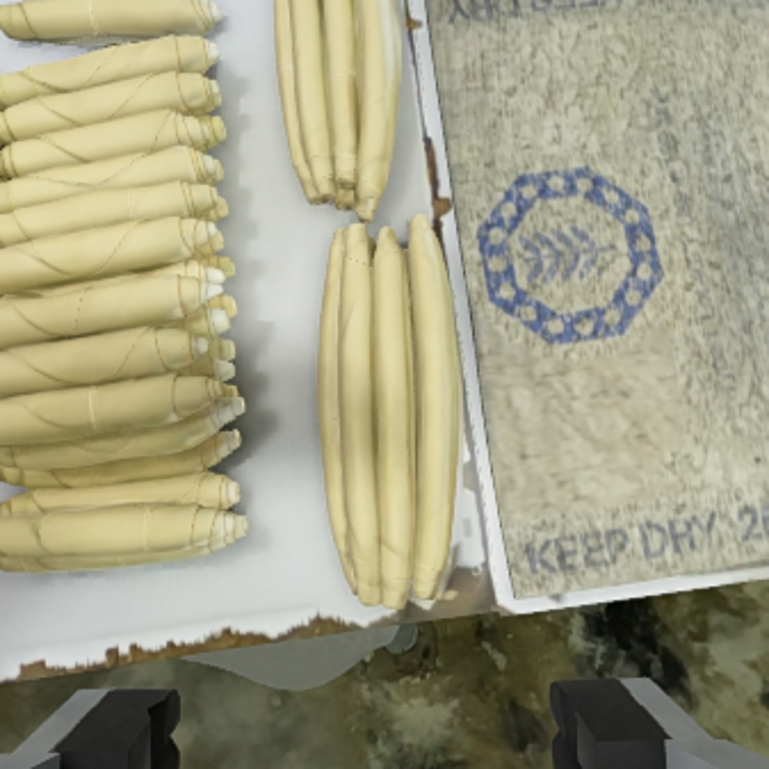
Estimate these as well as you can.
TCP to the point at x=498, y=569 along tool axis:
34.5cm
the point at x=498, y=569 side relative to gripper (left/right):
right
pre-approach gripper alignment for the point at x=332, y=217:
left 3.3cm and up 22.2cm
sideways move to the point at x=573, y=507:
right 17.0cm
fingertips to the point at x=332, y=217 along approach axis:
34.8cm
